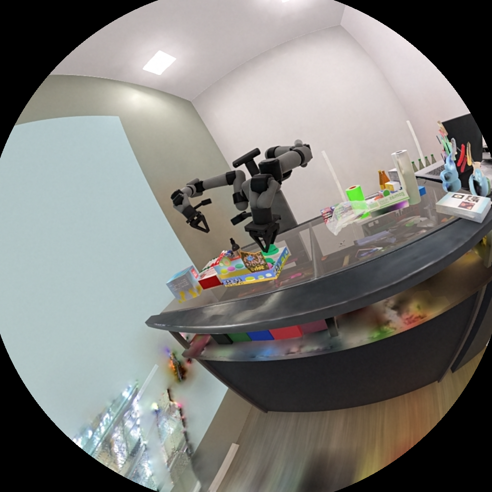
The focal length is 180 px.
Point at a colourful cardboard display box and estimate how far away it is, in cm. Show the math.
Pixel: (227, 266)
Endpoints: (216, 271), (285, 261)
Apparent size = sqrt((285 - 216)**2 + (271 - 261)**2) = 70 px
True size ~ 21.7 cm
Distance from the camera = focal length * true size / apparent size = 180 * 21.7 / 70 = 55.8 cm
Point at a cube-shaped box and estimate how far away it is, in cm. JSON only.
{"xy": [189, 278], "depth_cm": 60.8}
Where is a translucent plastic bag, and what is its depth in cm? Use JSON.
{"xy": [341, 221], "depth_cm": 43.3}
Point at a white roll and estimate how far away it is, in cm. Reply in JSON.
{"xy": [410, 178], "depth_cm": 34.0}
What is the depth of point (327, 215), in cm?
60.7
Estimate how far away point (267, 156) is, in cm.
85.8
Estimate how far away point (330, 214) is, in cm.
60.0
